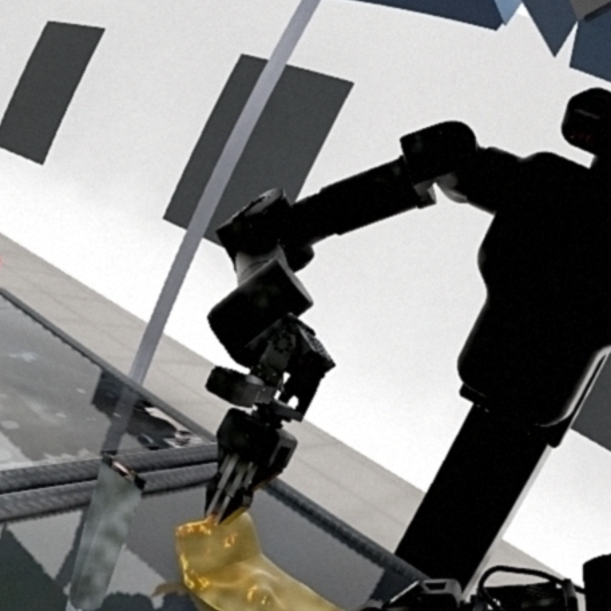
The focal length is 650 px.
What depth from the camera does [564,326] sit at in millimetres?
834

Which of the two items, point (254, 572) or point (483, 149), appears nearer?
point (254, 572)

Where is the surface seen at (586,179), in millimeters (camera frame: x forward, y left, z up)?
(828, -376, 185)

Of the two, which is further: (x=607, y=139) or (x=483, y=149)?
(x=483, y=149)

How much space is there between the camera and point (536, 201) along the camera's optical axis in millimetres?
855

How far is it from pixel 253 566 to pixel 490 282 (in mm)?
504

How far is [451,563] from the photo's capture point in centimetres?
105.1

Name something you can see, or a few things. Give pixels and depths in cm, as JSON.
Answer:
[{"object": "crinkled gold sheet", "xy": [285, 608], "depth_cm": 68.6}]

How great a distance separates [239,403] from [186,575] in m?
0.211

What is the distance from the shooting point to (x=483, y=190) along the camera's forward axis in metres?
0.922

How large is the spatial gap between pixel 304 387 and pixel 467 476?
42.1 cm

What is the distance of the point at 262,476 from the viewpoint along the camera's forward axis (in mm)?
737

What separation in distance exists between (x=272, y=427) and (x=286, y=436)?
0.024 metres

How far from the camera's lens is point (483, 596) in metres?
0.624

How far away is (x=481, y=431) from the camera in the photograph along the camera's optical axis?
106.1 centimetres

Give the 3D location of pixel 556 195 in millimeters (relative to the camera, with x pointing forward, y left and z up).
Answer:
(842, -338, 161)

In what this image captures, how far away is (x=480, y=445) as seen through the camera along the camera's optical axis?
1058mm

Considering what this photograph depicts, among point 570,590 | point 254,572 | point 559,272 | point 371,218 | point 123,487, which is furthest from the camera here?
point 371,218
